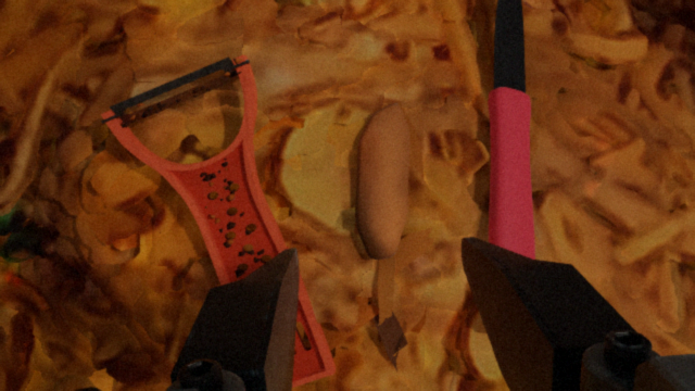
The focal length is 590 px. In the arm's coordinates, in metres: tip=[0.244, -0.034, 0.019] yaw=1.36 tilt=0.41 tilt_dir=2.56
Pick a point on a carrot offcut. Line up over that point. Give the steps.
Carrot offcut: pixel (386, 142)
Where the gripper would land: (339, 253)
Gap right in the image ≈ 0.019 m
Gap up in the image ≈ 0.038 m
Image right, in the arm's axes = (cos(yaw), sin(yaw)) = (cos(1.36), sin(1.36)) = (0.209, 0.978)
Image up, in the arm's axes = (-sin(yaw), cos(yaw)) = (-0.978, 0.209)
Move = gap right × image right + gap up × image up = 0.019 × (0.209, 0.978) + 0.038 × (-0.978, 0.209) = (-0.033, 0.027) m
Goal = tip + move = (0.244, -0.034) + (-0.033, 0.027) = (0.211, -0.007) m
Distance to move = √((-0.033)² + 0.027²) = 0.043 m
Lined up before moving (within 0.02 m)? 0.043 ≥ 0.02, so no
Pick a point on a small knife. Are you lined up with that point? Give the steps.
Small knife: pixel (515, 224)
Where the gripper would land: (339, 253)
Gap right in the image ≈ 0.067 m
Gap up in the image ≈ 0.006 m
Image right, in the arm's axes = (cos(yaw), sin(yaw)) = (cos(1.36), sin(1.36)) = (0.209, 0.978)
Image up, in the arm's axes = (-sin(yaw), cos(yaw)) = (-0.978, 0.209)
Move = gap right × image right + gap up × image up = 0.067 × (0.209, 0.978) + 0.006 × (-0.978, 0.209) = (0.008, 0.067) m
Goal = tip + move = (0.244, -0.034) + (0.008, 0.067) = (0.252, 0.033) m
Distance to move = √(0.008² + 0.067²) = 0.067 m
Lined up (within 0.02 m)? 0.067 ≥ 0.02, so no
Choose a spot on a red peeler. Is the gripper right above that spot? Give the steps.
Red peeler: pixel (201, 179)
Where the gripper would land: (339, 253)
Gap right in the image ≈ -0.046 m
Gap up in the image ≈ 0.028 m
Image right, in the arm's axes = (cos(yaw), sin(yaw)) = (cos(1.36), sin(1.36)) = (0.209, 0.978)
Image up, in the arm's axes = (-sin(yaw), cos(yaw)) = (-0.978, 0.209)
Move = gap right × image right + gap up × image up = -0.046 × (0.209, 0.978) + 0.028 × (-0.978, 0.209) = (-0.037, -0.039) m
Goal = tip + move = (0.244, -0.034) + (-0.037, -0.039) = (0.207, -0.073) m
Distance to move = √((-0.037)² + (-0.039)²) = 0.054 m
Lined up (within 0.02 m)? 0.054 ≥ 0.02, so no
